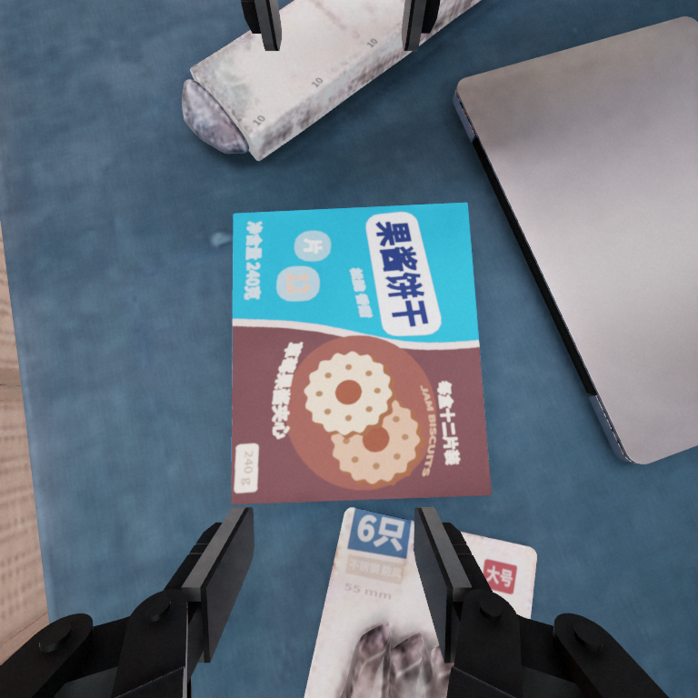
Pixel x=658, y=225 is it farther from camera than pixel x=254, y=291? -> Yes.
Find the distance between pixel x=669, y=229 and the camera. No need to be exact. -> 8 inches.
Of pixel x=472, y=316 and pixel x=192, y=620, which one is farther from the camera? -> Pixel x=472, y=316.
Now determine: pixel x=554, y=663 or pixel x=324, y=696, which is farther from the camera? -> Pixel x=324, y=696.
